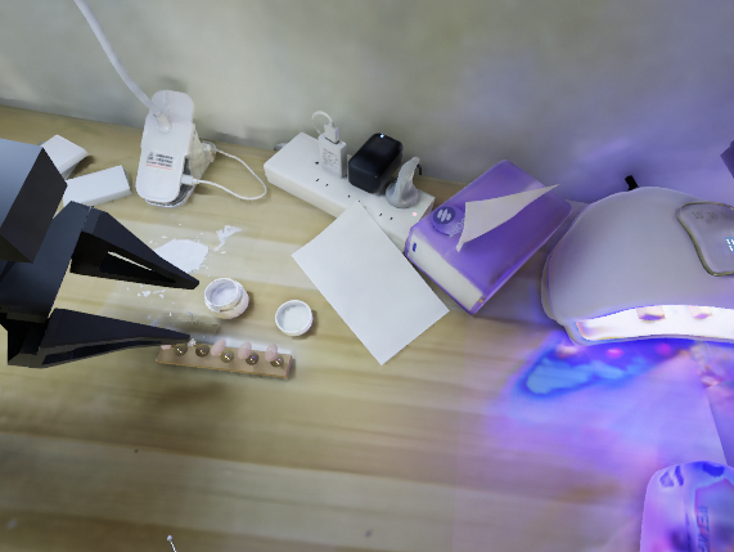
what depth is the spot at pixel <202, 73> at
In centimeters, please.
About 38.9 centimeters
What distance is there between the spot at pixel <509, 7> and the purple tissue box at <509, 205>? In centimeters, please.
About 17.1 centimeters
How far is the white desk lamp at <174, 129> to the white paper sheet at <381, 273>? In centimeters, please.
About 27.3 centimeters
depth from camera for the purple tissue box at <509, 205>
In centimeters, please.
About 26.6 centimeters
